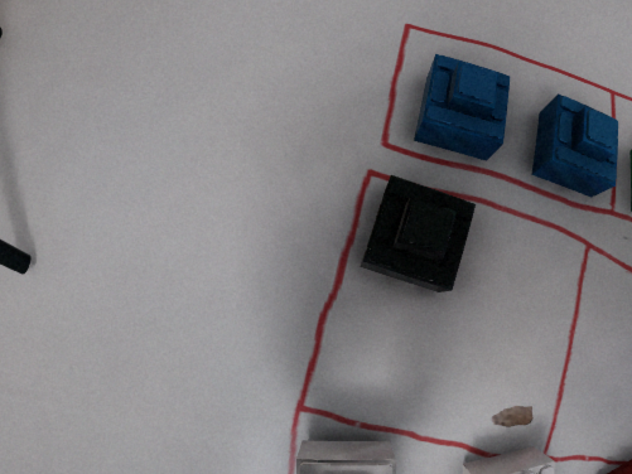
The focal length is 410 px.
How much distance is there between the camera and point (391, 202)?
135mm

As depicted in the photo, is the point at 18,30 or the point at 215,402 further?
the point at 18,30

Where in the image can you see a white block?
[342, 469]

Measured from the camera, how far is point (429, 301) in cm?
15.0

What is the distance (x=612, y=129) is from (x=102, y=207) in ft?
0.70

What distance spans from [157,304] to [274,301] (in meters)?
0.05

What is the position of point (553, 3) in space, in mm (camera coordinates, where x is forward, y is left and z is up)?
(171, -126, 129)

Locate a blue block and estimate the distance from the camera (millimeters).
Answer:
(567, 156), 135 millimeters

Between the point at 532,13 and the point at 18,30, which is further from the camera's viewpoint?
the point at 18,30

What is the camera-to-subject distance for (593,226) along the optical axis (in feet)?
0.49

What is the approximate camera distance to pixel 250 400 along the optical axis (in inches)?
5.83

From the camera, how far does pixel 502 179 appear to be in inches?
6.16

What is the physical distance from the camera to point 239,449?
0.476ft

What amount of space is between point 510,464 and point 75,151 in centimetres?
23.2

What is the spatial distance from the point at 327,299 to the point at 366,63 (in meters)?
0.10

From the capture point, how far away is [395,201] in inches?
5.34

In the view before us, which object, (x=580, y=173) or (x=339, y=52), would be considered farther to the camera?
(x=339, y=52)

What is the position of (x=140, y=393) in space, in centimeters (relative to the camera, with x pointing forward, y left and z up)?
(15.1, 7.4, -6.4)

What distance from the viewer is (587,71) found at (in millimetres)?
163

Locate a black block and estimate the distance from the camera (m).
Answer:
(429, 230), 0.124 m
